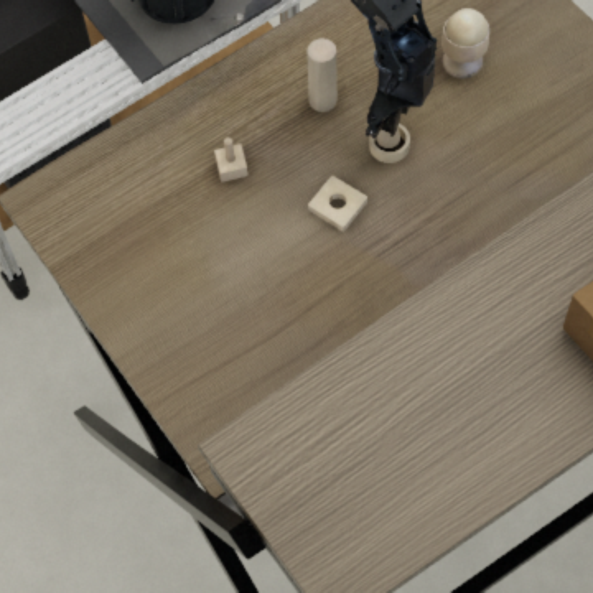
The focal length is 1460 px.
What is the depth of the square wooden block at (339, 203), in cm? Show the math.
True size ≈ 4.6 cm
Endpoints: (319, 191), (356, 215)
Size in pixels = √((356 - 319)² + (215 - 191)²) = 44 px
Depth = focal length · true size / size in pixels = 1460 · 4.6 / 44 = 152.6 cm
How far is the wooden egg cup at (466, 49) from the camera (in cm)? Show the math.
True size ≈ 4.5 cm
Endpoints: (441, 46), (485, 52)
Size in pixels = √((485 - 441)² + (52 - 46)²) = 44 px
Depth = focal length · true size / size in pixels = 1460 · 4.5 / 44 = 149.3 cm
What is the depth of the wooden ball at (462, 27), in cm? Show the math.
True size ≈ 4.0 cm
Endpoints: (446, 27), (487, 27)
Size in pixels = 487 - 446 = 41 px
Depth = focal length · true size / size in pixels = 1460 · 4.0 / 41 = 142.4 cm
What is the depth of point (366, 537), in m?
1.20
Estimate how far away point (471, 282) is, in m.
1.29
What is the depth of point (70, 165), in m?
1.55
